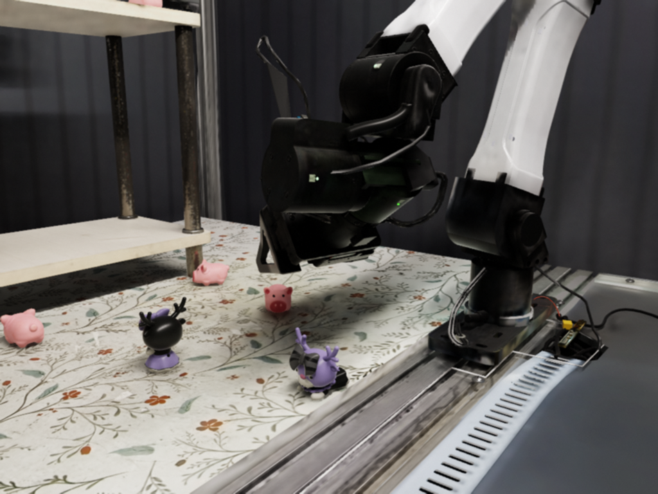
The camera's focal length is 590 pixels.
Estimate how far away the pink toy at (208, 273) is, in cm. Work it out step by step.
Physical size ≈ 4.1 cm
Opposite edges: (195, 270), (226, 277)
Apparent size = √((226 - 195)² + (277 - 270)²) = 32 px
Distance from the camera = focal length × physical size / apparent size = 590 × 4.1 / 32 = 75.6 cm
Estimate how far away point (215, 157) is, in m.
1.262
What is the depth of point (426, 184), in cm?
49.1
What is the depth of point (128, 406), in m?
0.467
